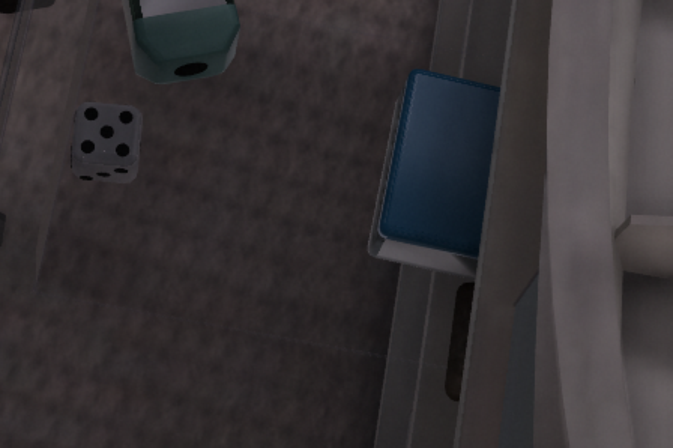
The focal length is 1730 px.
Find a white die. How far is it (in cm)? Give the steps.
Pixel: (102, 130)
Edge pixels: (102, 181), (109, 103)
Apparent size = √((109 − 102)² + (181 − 103)²) = 78 px
Real size ≈ 1.9 cm
Depth = focal length × real size / apparent size = 1730 × 1.9 / 78 = 42.1 cm
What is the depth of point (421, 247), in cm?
38.4
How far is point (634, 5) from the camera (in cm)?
28.8
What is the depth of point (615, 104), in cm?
27.0
